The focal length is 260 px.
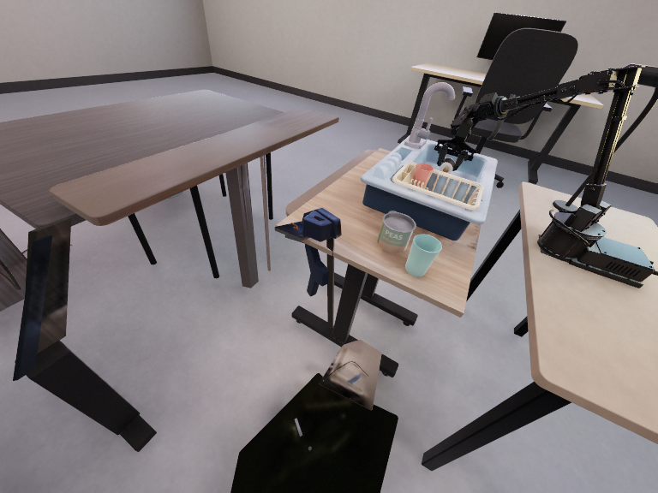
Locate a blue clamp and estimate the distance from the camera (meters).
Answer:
(321,229), 0.463 meters

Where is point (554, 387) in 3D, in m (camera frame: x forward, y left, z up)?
(0.398, -0.341, -0.213)

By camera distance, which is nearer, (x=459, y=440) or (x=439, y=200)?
(x=439, y=200)

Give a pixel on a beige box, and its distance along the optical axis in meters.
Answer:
(357,384), 0.812 meters

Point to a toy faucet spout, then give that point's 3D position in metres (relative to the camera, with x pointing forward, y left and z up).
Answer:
(436,88), at (0.677, -0.276, 0.406)

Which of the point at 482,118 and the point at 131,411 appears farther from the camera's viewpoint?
the point at 131,411

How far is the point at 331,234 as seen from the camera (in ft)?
1.591

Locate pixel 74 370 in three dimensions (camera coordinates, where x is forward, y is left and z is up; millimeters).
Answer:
(598, 576, -281)

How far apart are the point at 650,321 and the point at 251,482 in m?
0.913

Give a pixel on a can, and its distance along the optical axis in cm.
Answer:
(389,242), 51.9 cm

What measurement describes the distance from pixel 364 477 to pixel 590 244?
767 millimetres

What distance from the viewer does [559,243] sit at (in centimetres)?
61.4

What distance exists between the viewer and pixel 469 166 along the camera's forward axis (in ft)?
2.601

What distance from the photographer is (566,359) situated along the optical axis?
0.427 metres

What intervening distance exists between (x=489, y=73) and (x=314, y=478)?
2.493 meters

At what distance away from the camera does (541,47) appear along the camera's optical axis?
1702 millimetres

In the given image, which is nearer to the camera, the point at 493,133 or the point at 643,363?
the point at 643,363

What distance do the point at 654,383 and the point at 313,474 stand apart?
688 millimetres

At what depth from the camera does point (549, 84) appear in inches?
71.32

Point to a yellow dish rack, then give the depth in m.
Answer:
(407, 181), 0.614 m

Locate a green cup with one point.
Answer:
[424,254]

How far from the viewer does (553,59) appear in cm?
172.0

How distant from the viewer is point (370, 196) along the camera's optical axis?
2.049 feet
